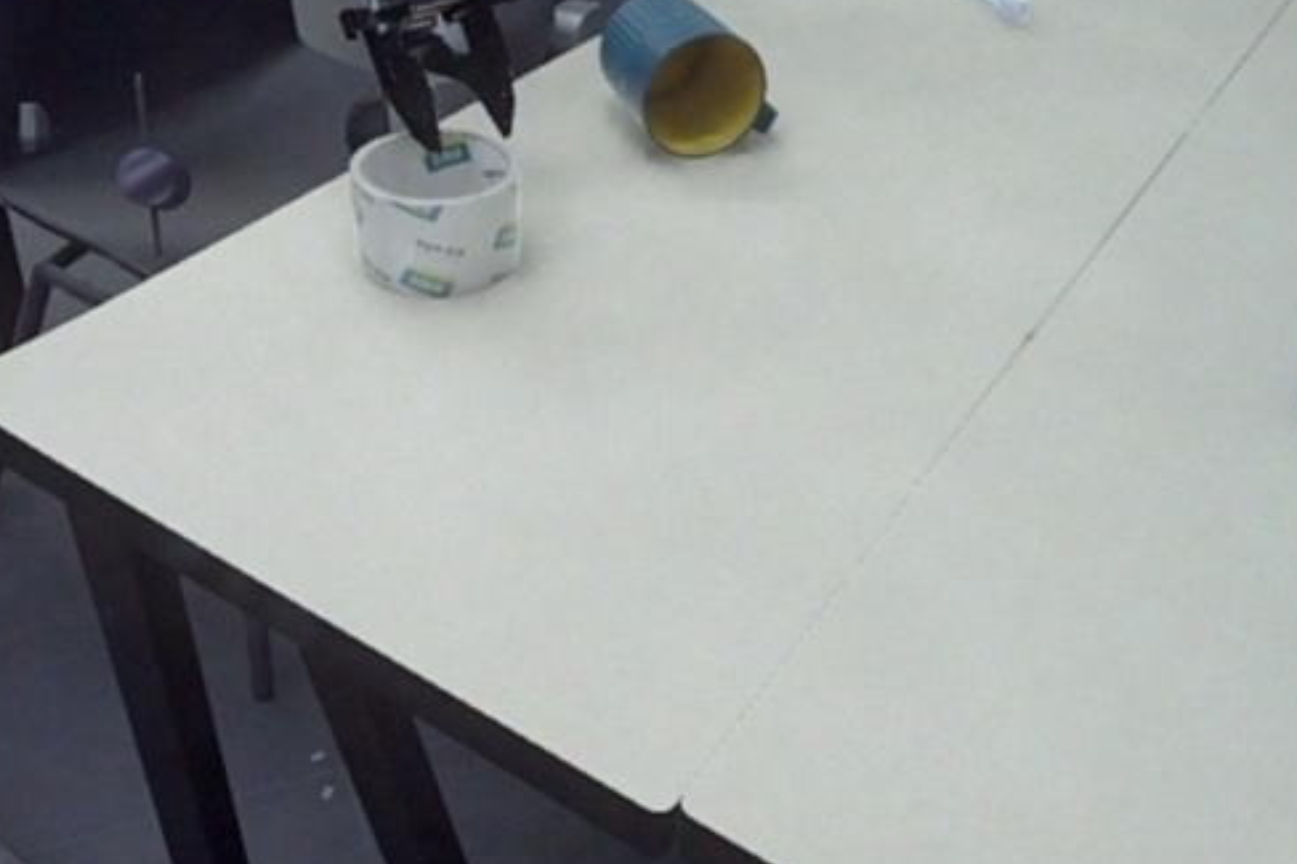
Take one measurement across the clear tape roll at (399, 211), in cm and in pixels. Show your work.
Real span: about 8.5 cm
Opposite edges: (353, 214), (517, 214)
Apparent span = 517 - 353 = 164 px
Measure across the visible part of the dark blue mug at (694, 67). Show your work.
Real span: about 7.9 cm
Opposite edges: (632, 115), (738, 34)
Apparent span = sqrt((738 - 632)^2 + (115 - 34)^2) = 133 px
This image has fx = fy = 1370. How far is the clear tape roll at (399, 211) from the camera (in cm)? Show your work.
Depth = focal length * real span / apparent span = 1370 * 8.5 / 164 = 71.0 cm
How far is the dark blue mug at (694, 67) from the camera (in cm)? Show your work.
Depth = focal length * real span / apparent span = 1370 * 7.9 / 133 = 81.4 cm
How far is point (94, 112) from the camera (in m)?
1.607
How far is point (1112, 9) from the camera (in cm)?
107.6
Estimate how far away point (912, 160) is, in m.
0.854
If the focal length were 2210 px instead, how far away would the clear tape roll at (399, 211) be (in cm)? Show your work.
Depth = focal length * real span / apparent span = 2210 * 8.5 / 164 = 114.5 cm
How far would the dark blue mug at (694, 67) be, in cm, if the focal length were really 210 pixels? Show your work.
Depth = focal length * real span / apparent span = 210 * 7.9 / 133 = 12.5 cm
